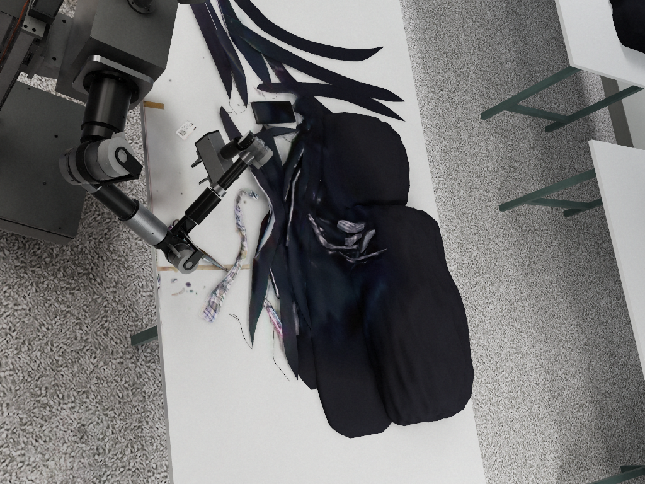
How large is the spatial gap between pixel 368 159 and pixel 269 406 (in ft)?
3.067

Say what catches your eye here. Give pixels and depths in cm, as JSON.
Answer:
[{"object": "patterned fabric strip", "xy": [215, 297], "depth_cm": 208.8}, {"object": "black pointed strap", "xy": [258, 292], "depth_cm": 218.2}, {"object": "dark garment", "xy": [350, 383], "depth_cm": 229.6}]

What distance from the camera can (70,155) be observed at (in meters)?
1.530

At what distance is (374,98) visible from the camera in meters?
2.748

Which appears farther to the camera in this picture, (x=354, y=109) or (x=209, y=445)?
(x=354, y=109)

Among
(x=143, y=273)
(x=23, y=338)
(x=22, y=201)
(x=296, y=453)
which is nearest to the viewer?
(x=296, y=453)

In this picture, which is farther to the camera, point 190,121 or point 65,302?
point 65,302

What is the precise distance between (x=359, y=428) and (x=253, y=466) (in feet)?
1.341

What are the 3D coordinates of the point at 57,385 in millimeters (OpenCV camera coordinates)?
(-992, 537, 2585)

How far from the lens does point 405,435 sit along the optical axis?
239.1 centimetres

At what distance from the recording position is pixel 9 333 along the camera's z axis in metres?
2.535

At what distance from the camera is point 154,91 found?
216.3cm

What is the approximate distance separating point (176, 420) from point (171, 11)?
1.085 meters

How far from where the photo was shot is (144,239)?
1.757m

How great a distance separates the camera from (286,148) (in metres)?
2.417

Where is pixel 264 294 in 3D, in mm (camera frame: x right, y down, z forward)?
(-183, 167, 2194)

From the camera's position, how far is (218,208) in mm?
2189

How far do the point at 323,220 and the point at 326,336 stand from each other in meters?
0.408
